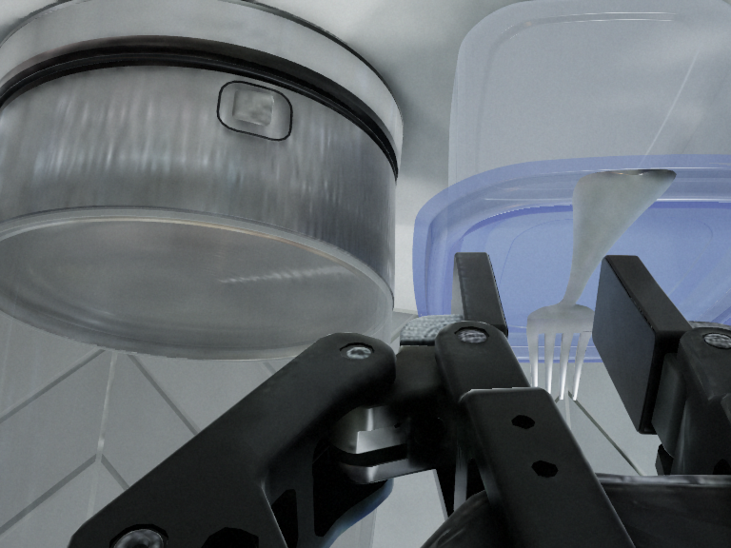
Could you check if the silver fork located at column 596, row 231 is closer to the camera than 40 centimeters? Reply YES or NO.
YES.
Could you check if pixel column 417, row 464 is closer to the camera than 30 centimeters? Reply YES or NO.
YES.
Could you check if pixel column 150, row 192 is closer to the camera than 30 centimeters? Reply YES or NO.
YES.
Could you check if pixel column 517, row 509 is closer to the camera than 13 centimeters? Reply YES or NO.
YES.
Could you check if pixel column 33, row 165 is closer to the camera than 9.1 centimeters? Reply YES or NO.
NO.
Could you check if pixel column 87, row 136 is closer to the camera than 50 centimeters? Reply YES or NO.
YES.
